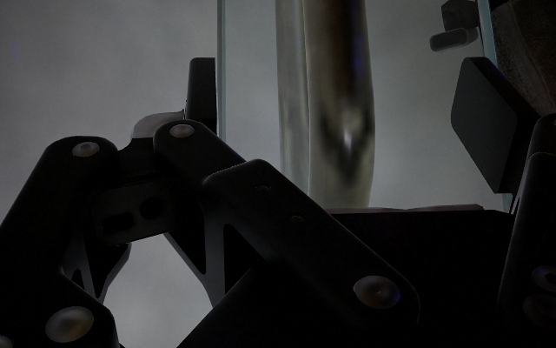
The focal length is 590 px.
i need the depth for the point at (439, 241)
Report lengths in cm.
9.8 centimeters

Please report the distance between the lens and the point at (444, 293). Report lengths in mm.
88 millimeters

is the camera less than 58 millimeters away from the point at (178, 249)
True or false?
false

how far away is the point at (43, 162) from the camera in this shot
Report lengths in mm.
109 millimeters

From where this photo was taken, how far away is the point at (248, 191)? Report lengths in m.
0.097 meters

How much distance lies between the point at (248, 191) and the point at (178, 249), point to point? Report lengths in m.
0.036 meters

